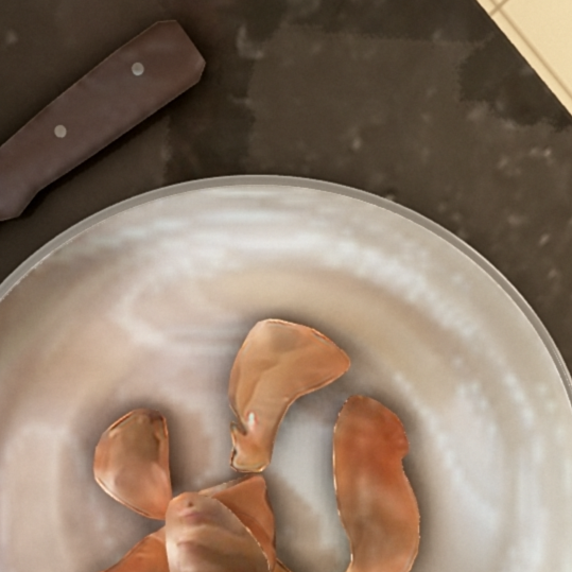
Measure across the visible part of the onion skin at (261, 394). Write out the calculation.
Physical span ~ 4.4 cm
Edge pixels: (231, 431), (315, 331)
Span in pixels = sqrt((315 - 231)**2 + (431 - 331)**2) = 131 px
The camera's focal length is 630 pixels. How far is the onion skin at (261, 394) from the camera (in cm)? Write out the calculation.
Distance = focal length * physical span / span in pixels = 630 * 4.4 / 131 = 21.2 cm
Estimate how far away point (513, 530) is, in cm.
21.3
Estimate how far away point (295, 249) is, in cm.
19.6
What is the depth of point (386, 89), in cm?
21.7
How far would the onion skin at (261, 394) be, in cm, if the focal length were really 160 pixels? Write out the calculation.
Distance = focal length * physical span / span in pixels = 160 * 4.4 / 131 = 5.4 cm
